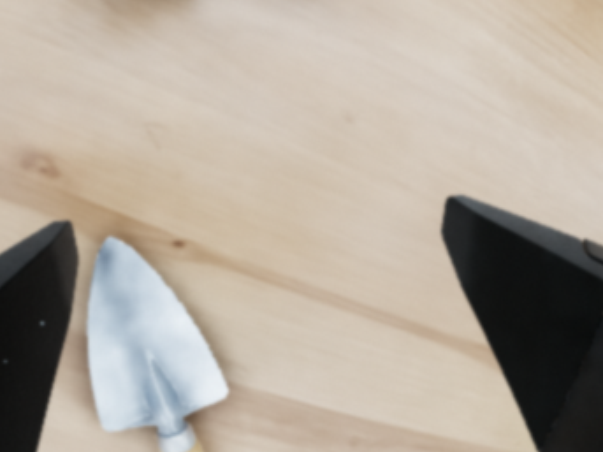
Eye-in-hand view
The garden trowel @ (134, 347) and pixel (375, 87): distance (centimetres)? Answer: 13.1
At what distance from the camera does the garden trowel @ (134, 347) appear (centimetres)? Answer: 18.6
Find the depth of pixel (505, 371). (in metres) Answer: 0.096
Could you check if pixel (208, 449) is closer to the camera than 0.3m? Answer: Yes.
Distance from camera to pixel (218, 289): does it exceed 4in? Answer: Yes.
